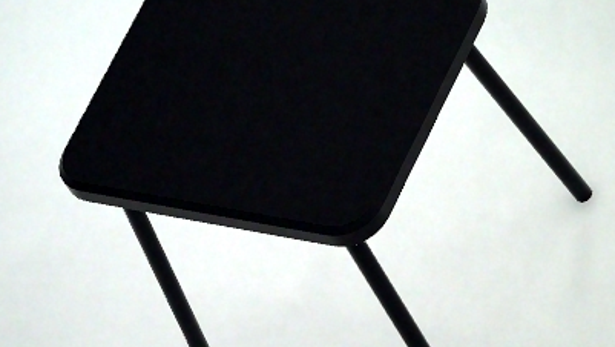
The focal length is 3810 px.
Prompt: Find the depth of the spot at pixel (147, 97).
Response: Roughly 14.9 feet

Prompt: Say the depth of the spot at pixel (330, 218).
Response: Roughly 14.2 feet

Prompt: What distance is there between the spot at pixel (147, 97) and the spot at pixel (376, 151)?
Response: Roughly 1.1 feet

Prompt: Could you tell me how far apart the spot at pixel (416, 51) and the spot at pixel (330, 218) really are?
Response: Roughly 0.8 feet

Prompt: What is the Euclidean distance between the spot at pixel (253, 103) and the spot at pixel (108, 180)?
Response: Roughly 0.6 feet

